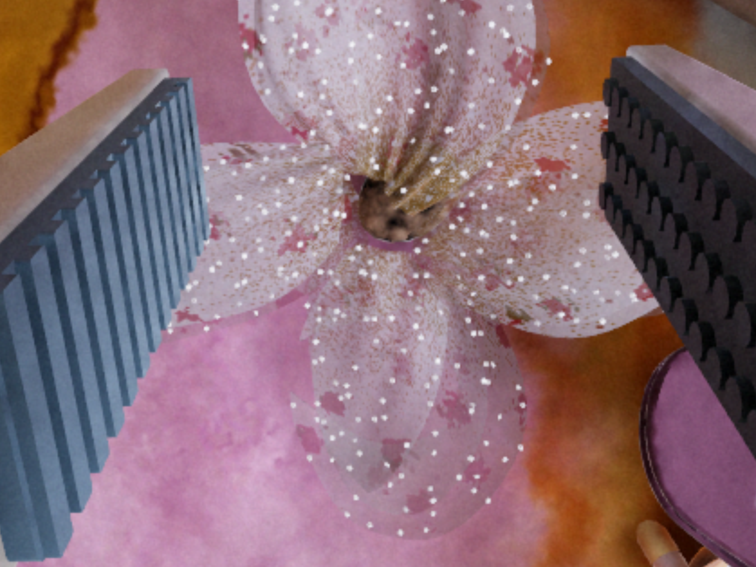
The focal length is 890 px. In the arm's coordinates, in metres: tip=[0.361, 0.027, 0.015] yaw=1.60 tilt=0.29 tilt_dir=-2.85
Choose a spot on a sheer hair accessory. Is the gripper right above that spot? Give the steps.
Sheer hair accessory: at (419, 87)
Spot straight below the gripper: (414, 138)
Error right in the image ≈ 0.001 m
Error up in the image ≈ 0.008 m
Image right, in the arm's axes = (cos(yaw), sin(yaw)) = (cos(1.60), sin(1.60)) = (-0.029, 1.000)
Image up, in the arm's axes = (-sin(yaw), cos(yaw)) = (-1.000, -0.029)
Move = error right * image right + error up * image up = 0.001 * (-0.029, 1.000) + 0.008 * (-1.000, -0.029) = (-0.008, 0.001) m
Goal = tip + move = (0.361, 0.027) + (-0.008, 0.001) = (0.353, 0.028) m
Length of the move = sqrt((-0.008)^2 + 0.001^2) = 0.008 m
Lined up (within 0.02 m)? 0.008 < 0.02, so yes
